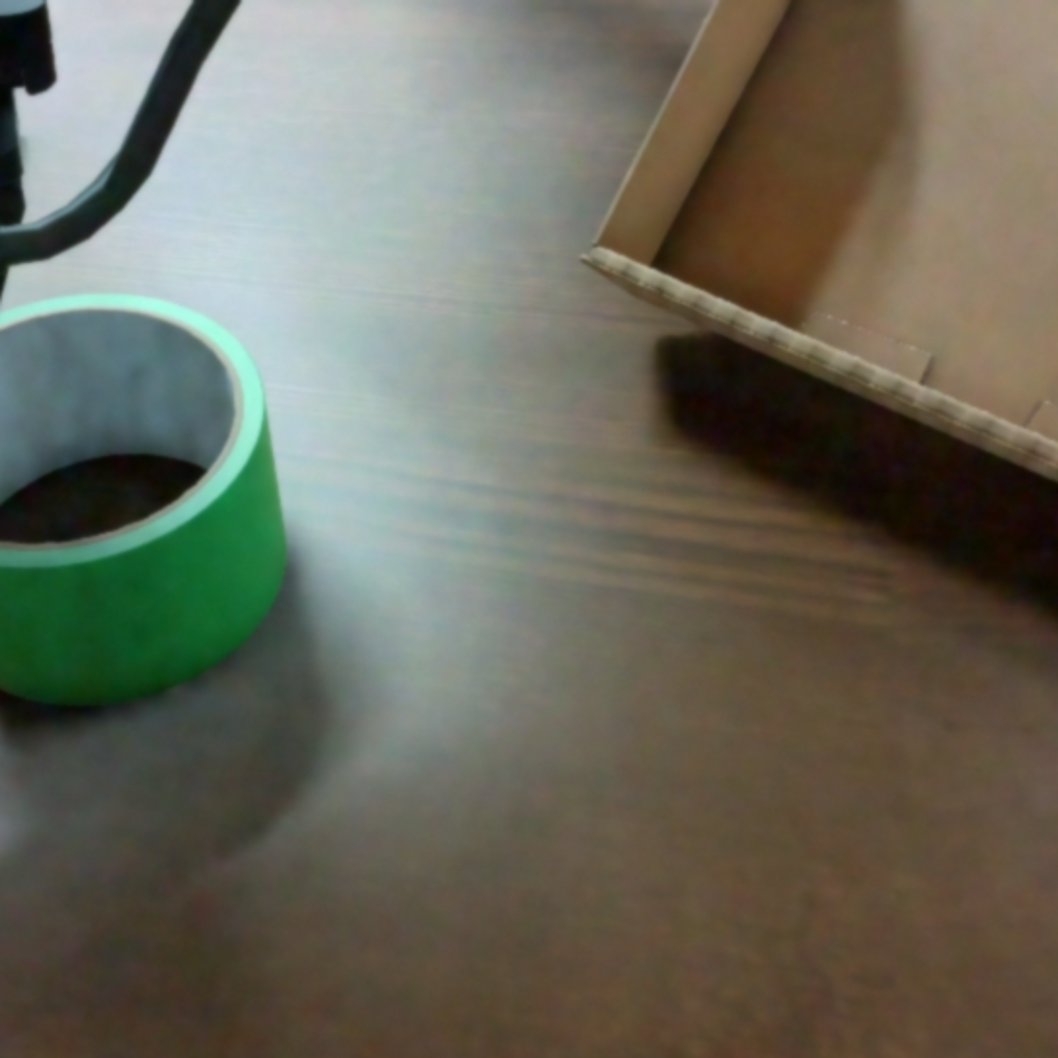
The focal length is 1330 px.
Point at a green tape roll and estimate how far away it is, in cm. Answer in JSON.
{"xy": [193, 593], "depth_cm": 29.4}
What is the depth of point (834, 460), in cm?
35.2
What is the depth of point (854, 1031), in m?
0.253
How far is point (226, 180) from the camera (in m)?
0.448
